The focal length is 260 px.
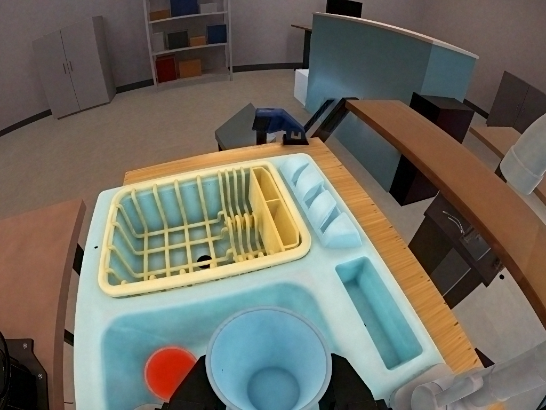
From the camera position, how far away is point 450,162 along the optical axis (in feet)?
1.098

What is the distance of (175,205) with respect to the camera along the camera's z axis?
279mm

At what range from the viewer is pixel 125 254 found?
23.5cm

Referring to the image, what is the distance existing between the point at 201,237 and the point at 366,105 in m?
0.398

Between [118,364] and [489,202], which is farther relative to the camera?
[489,202]

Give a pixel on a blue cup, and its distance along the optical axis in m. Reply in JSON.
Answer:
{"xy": [278, 341], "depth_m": 0.125}

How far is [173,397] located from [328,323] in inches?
4.64

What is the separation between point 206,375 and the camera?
9.6 cm

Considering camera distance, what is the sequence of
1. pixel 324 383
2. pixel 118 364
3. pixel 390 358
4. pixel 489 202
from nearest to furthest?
1. pixel 324 383
2. pixel 118 364
3. pixel 390 358
4. pixel 489 202

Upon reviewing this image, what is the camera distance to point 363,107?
1.511 ft

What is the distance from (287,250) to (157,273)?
0.451 feet

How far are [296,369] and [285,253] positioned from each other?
0.092 metres

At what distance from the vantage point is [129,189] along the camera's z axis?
0.253 metres

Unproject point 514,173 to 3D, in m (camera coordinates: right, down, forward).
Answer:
(0.100, -0.013, 0.073)

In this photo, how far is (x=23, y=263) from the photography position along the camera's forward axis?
28.5cm

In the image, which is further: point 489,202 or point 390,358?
point 489,202

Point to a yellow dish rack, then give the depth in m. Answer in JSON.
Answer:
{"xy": [282, 228], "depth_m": 0.246}

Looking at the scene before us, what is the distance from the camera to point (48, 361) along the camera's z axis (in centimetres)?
19.2

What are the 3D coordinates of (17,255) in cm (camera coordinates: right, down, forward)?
(-45.5, 9.1, 29.3)
